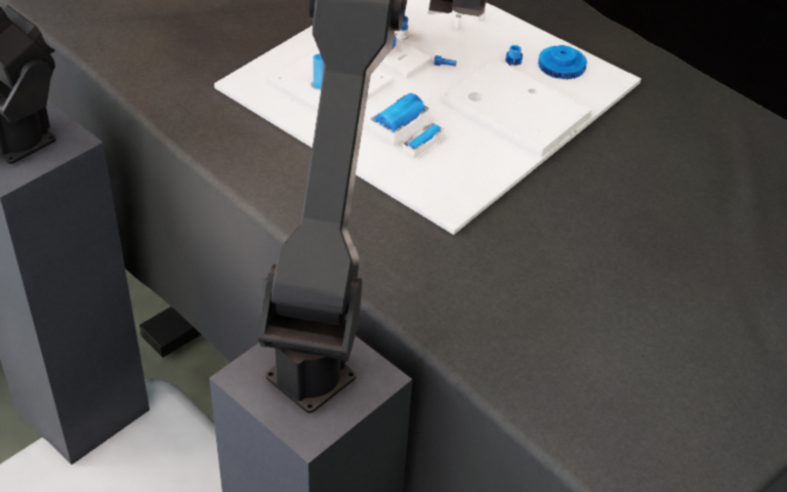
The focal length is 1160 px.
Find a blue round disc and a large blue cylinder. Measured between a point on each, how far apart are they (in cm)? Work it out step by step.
Blue round disc: pixel (561, 67), depth ≈ 148.9 cm
Large blue cylinder: pixel (396, 112), depth ≈ 137.4 cm
Offset across the image ≈ 22.3 cm
Depth offset = 148.9 − 137.4 = 11.5 cm
Total distance = √(offset across the image² + depth offset²) = √(22.3² + 11.5²) = 25.1 cm
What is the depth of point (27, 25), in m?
1.27
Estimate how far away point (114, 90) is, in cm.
144.8
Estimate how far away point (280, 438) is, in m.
1.09
